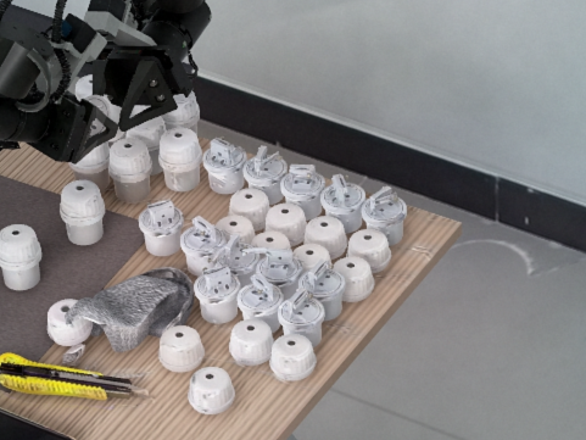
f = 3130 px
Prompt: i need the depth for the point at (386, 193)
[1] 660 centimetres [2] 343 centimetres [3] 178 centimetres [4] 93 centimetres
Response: 2

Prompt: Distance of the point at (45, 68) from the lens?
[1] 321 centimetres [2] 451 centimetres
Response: 1

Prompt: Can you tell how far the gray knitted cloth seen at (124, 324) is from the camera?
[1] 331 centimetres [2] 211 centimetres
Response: 1

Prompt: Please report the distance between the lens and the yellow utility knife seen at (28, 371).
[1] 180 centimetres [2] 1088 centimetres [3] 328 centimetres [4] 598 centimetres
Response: 3

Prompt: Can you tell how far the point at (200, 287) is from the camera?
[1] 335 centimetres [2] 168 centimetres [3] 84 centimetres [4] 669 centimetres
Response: 1

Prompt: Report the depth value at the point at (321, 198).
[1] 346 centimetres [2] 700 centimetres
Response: 1

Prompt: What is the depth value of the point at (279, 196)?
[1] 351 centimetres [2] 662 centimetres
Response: 1

